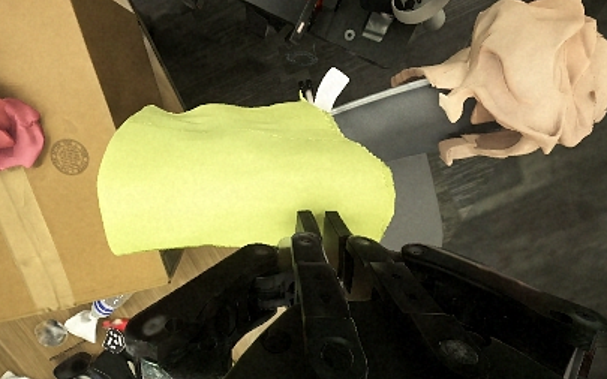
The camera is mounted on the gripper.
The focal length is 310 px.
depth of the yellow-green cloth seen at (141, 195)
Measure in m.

The yellow-green cloth seen at (141, 195) sits about 0.146 m away.

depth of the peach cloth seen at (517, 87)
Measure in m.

The peach cloth seen at (517, 87) sits about 0.322 m away.

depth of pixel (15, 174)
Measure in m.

Pixel (15, 174) sits about 0.398 m away.

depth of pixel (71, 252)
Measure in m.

Pixel (71, 252) sits about 0.444 m away.

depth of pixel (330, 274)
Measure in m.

Pixel (330, 274) sits about 0.095 m away.

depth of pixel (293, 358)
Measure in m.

Pixel (293, 358) sits about 0.076 m away.

